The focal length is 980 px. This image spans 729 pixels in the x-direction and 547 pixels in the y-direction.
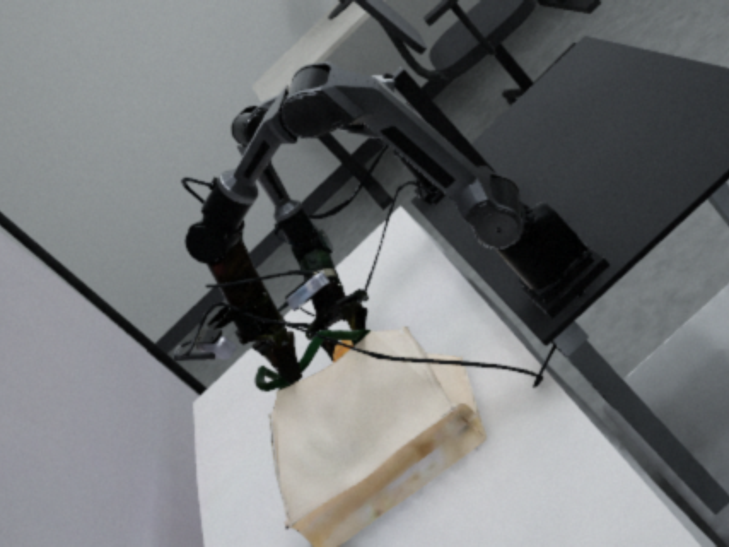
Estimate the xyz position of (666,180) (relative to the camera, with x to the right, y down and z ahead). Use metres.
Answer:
(0.419, -0.129, 1.356)

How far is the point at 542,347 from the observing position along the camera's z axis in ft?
9.322

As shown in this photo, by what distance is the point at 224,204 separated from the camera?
1.290m

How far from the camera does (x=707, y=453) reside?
1754 millimetres

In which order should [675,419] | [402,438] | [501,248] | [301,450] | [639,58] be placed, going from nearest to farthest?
[501,248] → [402,438] → [301,450] → [639,58] → [675,419]

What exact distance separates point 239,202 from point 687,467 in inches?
33.99

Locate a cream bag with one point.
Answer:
(379,411)

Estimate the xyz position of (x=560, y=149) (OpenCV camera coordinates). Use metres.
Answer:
(0.334, -0.211, 1.665)

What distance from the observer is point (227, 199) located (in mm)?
1285

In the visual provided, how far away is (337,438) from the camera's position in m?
1.473

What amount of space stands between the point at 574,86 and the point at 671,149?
44.6 cm

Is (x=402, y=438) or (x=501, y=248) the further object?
(x=402, y=438)

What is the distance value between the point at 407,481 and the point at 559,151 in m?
0.626

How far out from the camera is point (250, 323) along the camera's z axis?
135.3 centimetres

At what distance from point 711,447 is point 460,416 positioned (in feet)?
2.038

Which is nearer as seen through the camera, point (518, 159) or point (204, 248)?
point (204, 248)

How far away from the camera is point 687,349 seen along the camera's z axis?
1.989m

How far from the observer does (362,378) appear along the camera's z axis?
1498 millimetres
